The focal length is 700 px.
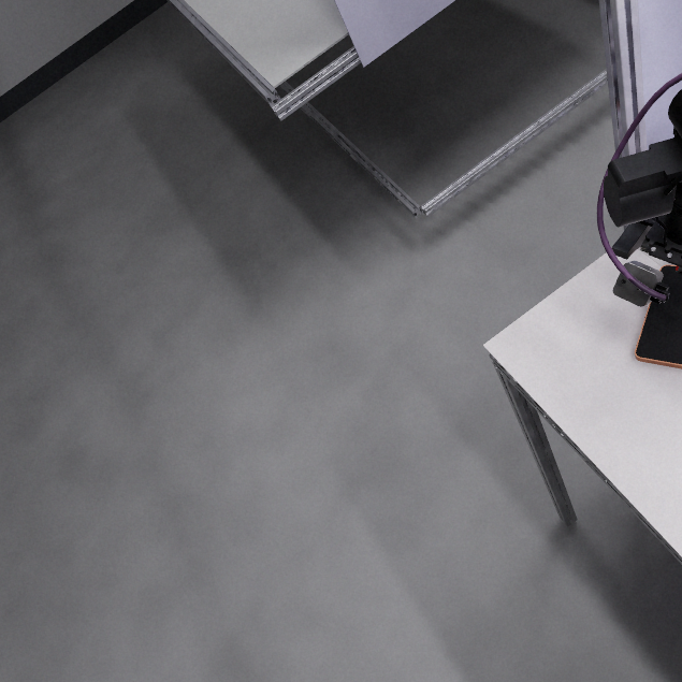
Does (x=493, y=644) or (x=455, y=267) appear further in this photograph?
(x=455, y=267)

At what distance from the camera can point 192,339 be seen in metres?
2.428

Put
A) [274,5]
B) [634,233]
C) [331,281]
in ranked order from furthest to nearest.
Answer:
[331,281], [274,5], [634,233]

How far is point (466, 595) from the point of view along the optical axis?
1618mm

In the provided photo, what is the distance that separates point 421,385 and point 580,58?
4.381 feet

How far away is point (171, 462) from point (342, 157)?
1265mm

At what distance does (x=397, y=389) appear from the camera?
1.996 m

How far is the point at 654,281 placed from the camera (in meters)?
0.784

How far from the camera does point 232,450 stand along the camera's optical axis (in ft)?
6.925

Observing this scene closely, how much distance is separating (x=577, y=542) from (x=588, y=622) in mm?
174

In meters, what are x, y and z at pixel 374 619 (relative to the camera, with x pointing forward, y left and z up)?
(1.675, -0.081, -0.669)

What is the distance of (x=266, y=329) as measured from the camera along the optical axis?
7.611ft

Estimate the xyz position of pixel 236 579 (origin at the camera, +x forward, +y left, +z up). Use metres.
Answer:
(1.877, 0.276, -0.637)

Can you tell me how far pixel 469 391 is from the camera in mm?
1901

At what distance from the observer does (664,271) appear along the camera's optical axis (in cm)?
98.9

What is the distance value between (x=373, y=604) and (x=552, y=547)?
1.483 feet

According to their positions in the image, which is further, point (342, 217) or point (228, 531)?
point (342, 217)

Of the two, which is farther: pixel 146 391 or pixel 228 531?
pixel 146 391

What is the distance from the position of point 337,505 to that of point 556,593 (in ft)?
1.987

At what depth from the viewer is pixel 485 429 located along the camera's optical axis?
1.823 m

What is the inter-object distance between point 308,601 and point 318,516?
0.222 meters

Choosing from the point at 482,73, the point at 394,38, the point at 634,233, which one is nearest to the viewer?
the point at 634,233

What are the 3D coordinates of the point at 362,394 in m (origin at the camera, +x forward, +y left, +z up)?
(2.034, -0.064, -0.157)
